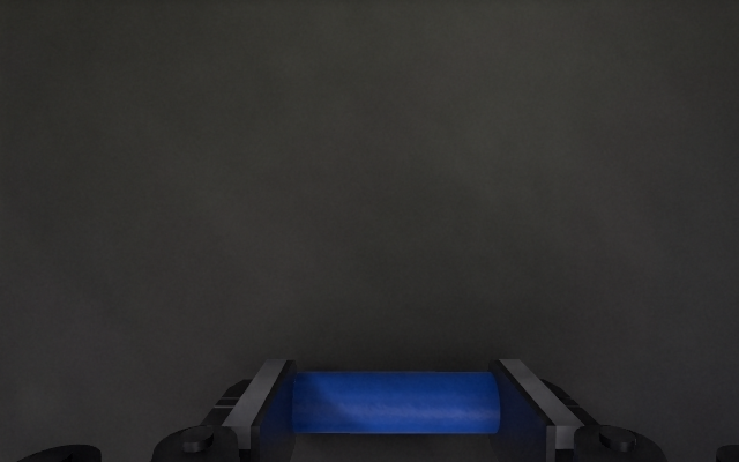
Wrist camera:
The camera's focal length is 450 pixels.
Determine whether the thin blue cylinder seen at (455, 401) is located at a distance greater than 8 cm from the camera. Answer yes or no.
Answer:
yes
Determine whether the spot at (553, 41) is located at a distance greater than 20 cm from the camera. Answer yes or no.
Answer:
no
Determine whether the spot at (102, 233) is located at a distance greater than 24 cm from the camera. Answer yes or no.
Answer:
no
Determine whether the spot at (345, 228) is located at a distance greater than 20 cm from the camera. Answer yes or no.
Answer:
no
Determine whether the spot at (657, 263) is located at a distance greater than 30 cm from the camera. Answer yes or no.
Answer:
no
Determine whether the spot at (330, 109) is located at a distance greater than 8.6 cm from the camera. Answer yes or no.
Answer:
yes
